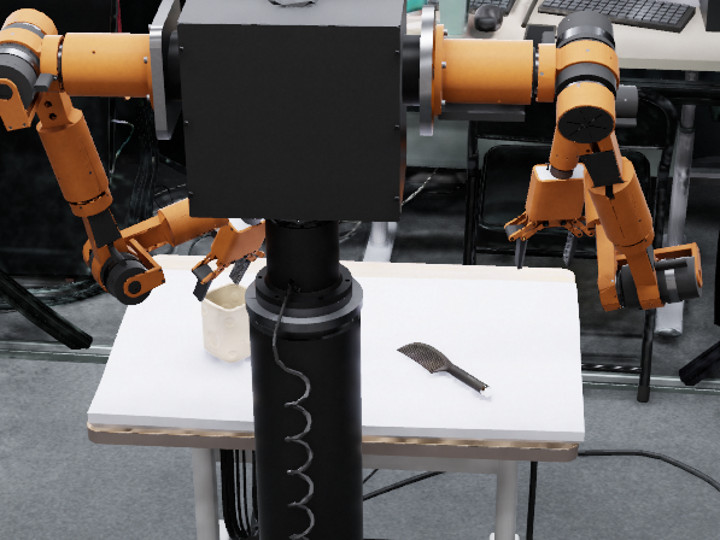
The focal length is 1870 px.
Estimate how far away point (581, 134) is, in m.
2.371
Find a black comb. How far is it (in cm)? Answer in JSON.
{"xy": [423, 353], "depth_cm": 318.9}
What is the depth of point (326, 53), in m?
2.317
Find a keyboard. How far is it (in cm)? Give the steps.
Location: (557, 4)
Edge pixels: (539, 5), (695, 14)
Size in the image = √((695 - 539)² + (14 - 5)²) = 156 px
True size ≈ 35.4 cm
Distance from the camera = focal length × true size / size in the image = 1870 × 35.4 / 156 = 424.3 cm
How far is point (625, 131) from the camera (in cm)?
395.8
